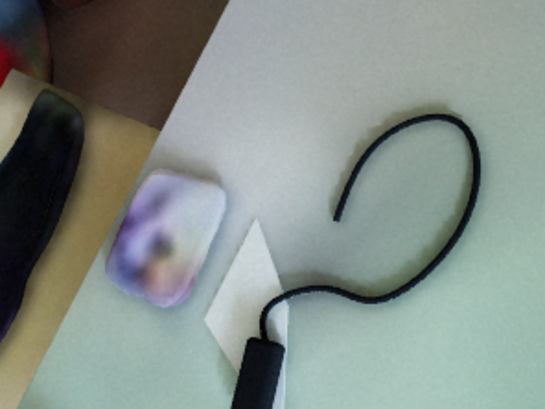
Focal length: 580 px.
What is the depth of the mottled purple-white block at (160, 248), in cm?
56.7
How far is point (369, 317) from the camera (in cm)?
46.5
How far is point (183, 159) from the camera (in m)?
0.615
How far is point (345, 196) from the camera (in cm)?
50.5
